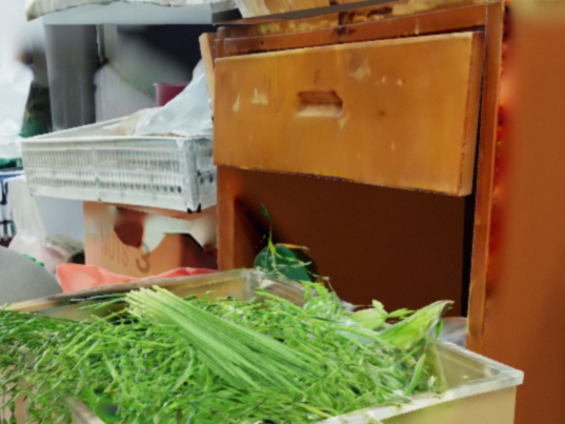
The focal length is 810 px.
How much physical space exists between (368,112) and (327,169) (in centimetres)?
8.4

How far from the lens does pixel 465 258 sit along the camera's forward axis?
1.34 meters

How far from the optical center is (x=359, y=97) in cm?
81.1

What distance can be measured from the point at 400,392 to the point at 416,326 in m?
0.16

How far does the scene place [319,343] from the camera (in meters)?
0.65

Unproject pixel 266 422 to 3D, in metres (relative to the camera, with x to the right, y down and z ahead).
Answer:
(-0.011, 0.145, 0.548)

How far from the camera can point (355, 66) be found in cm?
81.6

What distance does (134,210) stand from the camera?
1.59 m

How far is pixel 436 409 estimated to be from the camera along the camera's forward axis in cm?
58.3

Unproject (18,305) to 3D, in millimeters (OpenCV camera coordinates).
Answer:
(-289, 102, 853)

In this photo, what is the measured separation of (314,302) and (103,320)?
231mm

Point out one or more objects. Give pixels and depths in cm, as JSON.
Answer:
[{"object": "wooden drawer", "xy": [377, 91], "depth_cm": 79.0}]

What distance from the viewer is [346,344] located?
0.68 m

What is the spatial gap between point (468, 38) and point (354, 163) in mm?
175

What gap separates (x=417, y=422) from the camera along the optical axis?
1.881 feet
